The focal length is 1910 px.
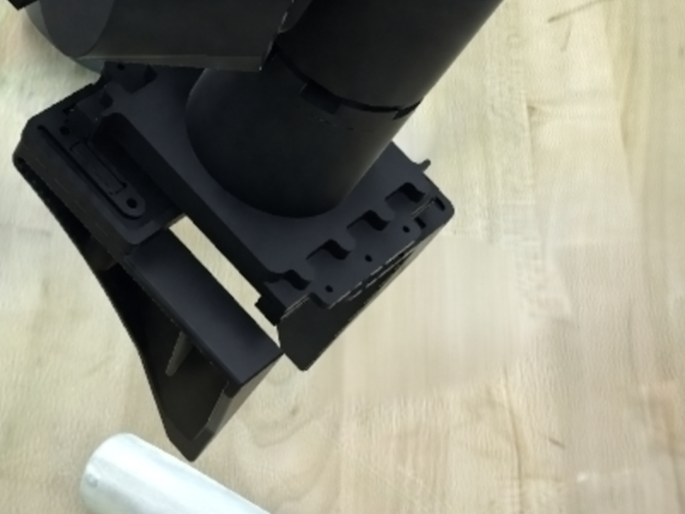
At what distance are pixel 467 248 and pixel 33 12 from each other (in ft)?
0.85

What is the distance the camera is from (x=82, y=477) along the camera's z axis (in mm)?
689

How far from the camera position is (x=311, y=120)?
1.734ft

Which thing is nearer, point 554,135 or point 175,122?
point 175,122

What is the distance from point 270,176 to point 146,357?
8.9cm

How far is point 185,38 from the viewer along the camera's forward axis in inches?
18.54

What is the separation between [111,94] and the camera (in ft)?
1.84

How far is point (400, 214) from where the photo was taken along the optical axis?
23.36 inches

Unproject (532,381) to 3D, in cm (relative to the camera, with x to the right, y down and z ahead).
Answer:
(7.5, 5.0, 76.3)

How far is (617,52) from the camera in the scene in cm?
93.0

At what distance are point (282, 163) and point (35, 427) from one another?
241 mm

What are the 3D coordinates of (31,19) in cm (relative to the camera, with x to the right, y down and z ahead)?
(-15.3, -11.7, 93.6)

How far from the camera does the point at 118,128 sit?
562mm

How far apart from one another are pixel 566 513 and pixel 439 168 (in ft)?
0.68

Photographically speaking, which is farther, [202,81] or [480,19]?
[202,81]

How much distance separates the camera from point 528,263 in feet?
2.67

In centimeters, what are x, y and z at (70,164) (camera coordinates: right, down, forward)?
(-8.0, -2.7, 56.3)

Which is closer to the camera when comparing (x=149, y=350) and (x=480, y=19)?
(x=480, y=19)

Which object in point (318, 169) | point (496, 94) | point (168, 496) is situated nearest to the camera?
point (318, 169)

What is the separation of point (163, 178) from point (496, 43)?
40.4 centimetres

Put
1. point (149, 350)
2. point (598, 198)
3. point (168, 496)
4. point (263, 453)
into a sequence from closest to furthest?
point (149, 350) → point (168, 496) → point (263, 453) → point (598, 198)

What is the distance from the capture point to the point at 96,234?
0.56 m

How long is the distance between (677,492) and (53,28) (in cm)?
34.1
